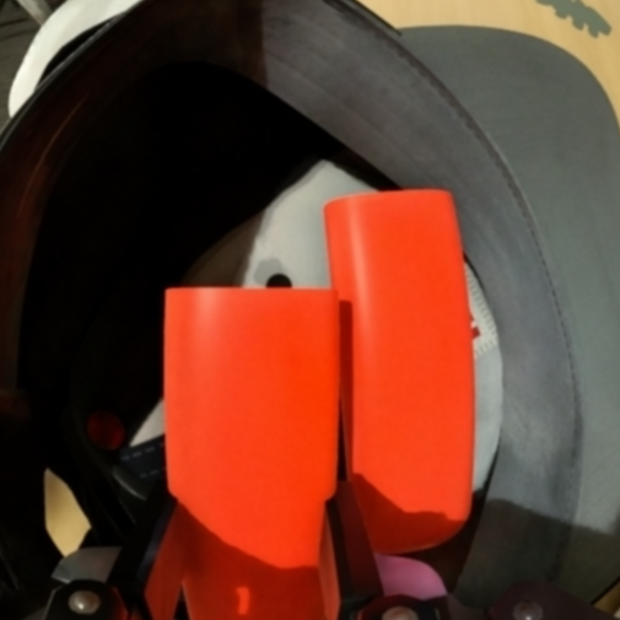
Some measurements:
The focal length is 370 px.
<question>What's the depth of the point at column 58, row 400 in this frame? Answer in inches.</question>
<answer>4.1 inches</answer>
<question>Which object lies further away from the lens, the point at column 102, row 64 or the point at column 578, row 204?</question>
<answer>The point at column 578, row 204</answer>
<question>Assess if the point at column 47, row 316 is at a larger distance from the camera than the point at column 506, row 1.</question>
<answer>No</answer>
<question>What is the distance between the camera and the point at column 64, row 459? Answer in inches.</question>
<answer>4.0 inches</answer>
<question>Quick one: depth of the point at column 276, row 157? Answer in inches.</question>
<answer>4.5 inches</answer>
